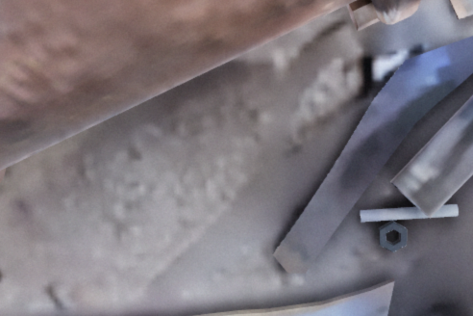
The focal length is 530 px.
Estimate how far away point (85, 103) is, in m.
0.183
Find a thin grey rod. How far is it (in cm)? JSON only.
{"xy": [392, 215], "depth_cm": 26.9}
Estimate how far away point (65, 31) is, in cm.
15.5
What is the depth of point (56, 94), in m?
0.173
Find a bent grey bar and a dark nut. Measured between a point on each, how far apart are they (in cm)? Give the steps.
Bent grey bar: at (361, 149), depth ≈ 26.7 cm
Dark nut: at (402, 232), depth ≈ 27.0 cm
Offset across the image ≈ 4.7 cm
Depth offset = 27.0 - 26.7 = 0.3 cm
Straight-line distance = sqrt(offset across the image^2 + depth offset^2) = sqrt(4.7^2 + 0.3^2) = 4.7 cm
